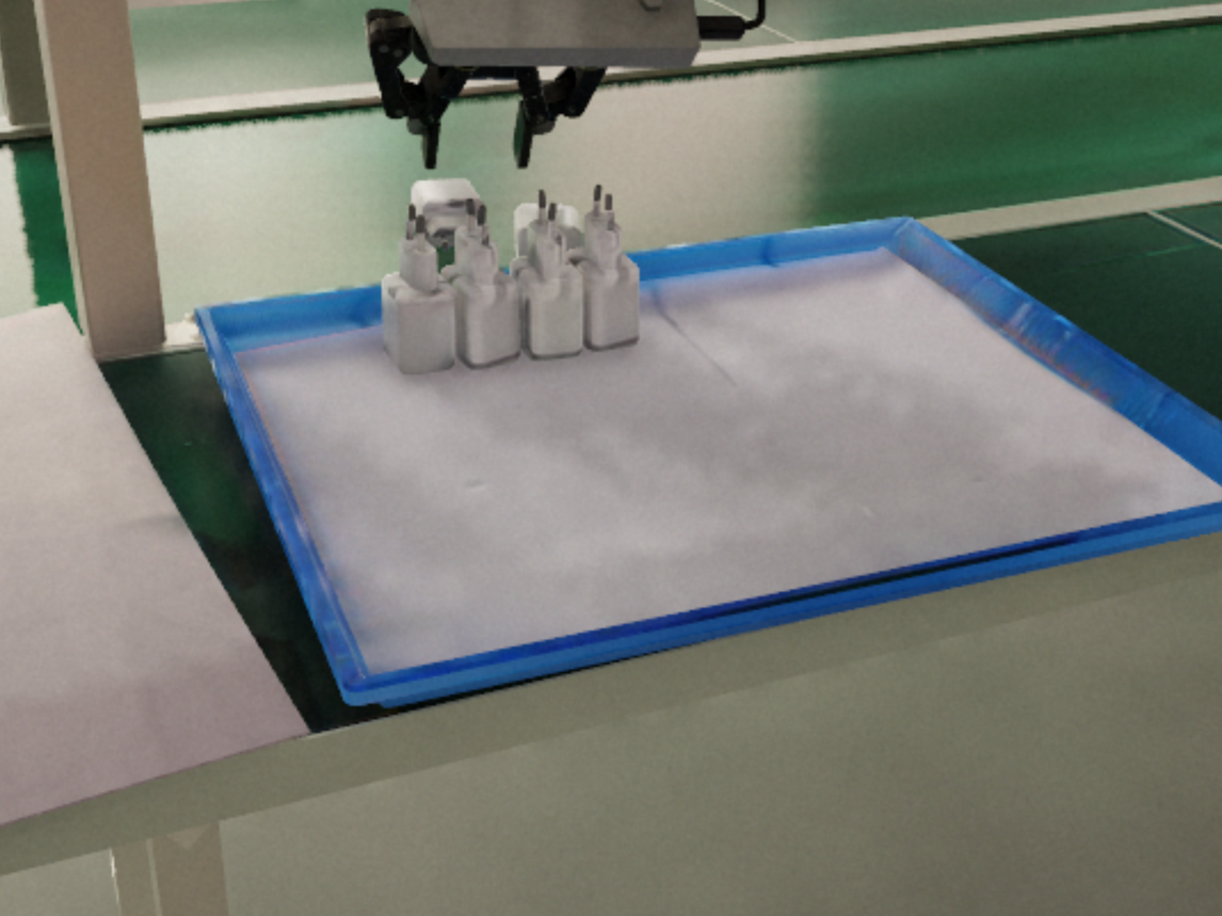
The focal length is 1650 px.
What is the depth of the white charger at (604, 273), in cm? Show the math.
Real size ≈ 7.4 cm
Edges: (592, 210), (619, 349)
Size in pixels = √((619 − 592)² + (349 − 210)²) = 142 px
Depth = focal length × real size ÷ size in pixels = 1650 × 7.4 ÷ 142 = 86.0 cm
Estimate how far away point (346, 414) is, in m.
0.798
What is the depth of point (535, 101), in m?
0.943
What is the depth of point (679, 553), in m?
0.689
